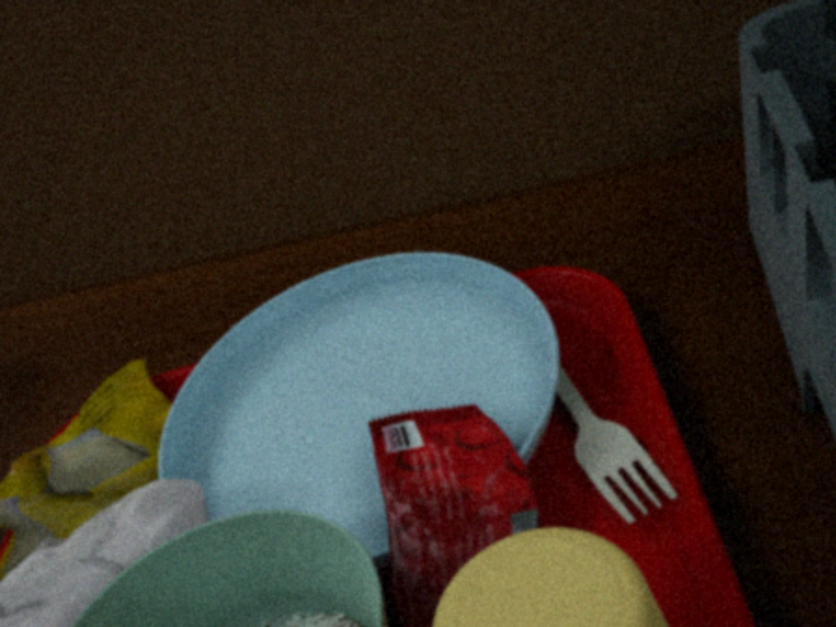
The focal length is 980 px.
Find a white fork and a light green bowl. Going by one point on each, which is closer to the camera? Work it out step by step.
White fork: pixel (594, 438), depth ≈ 40.4 cm
Light green bowl: pixel (148, 624), depth ≈ 35.8 cm
Compare the depths: 35.8 < 40.4
Closer to the camera: light green bowl
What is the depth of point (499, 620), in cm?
24.5
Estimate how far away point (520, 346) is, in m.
0.451
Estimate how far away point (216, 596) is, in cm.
37.0
